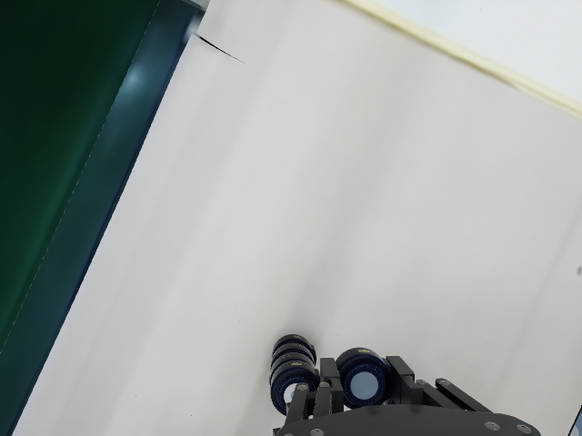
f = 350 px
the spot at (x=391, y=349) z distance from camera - 255 mm
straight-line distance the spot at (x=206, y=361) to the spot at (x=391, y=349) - 133 mm
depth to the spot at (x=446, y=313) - 255 mm
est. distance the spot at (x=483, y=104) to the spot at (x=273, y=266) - 191 mm
